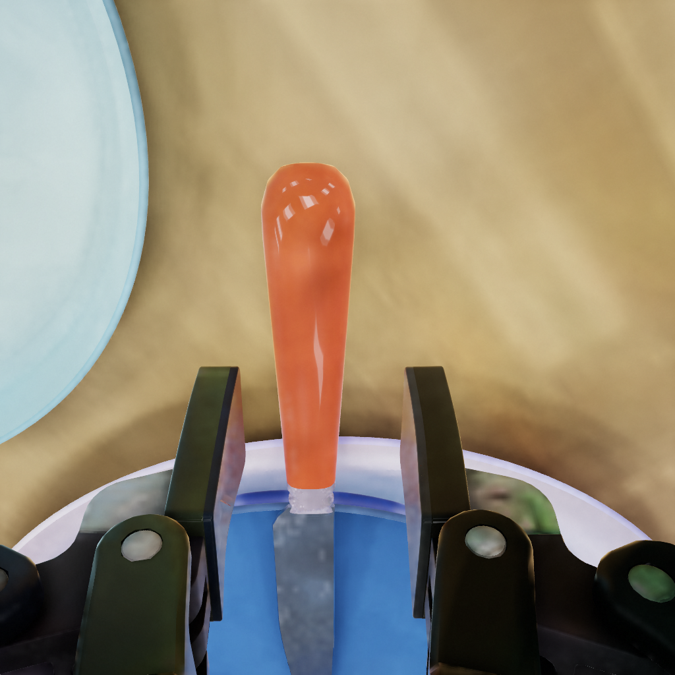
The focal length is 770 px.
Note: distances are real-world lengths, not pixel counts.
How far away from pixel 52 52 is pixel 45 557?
13.7 centimetres

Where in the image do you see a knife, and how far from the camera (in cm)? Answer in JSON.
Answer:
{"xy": [304, 360], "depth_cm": 15.9}

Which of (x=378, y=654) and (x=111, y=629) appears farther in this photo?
(x=378, y=654)

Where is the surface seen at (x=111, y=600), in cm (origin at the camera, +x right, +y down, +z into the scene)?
(-2.5, 3.0, 8.6)

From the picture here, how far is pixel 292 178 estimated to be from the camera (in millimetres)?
134

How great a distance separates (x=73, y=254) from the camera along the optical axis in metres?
0.184

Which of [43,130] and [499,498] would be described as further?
[43,130]

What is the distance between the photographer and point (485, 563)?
0.093 meters

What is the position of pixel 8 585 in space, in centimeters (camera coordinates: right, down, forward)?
(-3.8, 2.9, 8.9)

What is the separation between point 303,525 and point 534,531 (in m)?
0.108

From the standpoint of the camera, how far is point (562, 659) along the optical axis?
0.303 feet

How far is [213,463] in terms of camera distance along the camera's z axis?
4.36 inches

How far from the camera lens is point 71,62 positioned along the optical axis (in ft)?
0.528

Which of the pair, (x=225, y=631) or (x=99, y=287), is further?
(x=225, y=631)

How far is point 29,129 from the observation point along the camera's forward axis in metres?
0.168

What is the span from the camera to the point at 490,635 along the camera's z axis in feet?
0.273

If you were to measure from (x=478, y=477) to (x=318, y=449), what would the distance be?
0.227 ft

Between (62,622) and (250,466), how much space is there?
0.367 ft
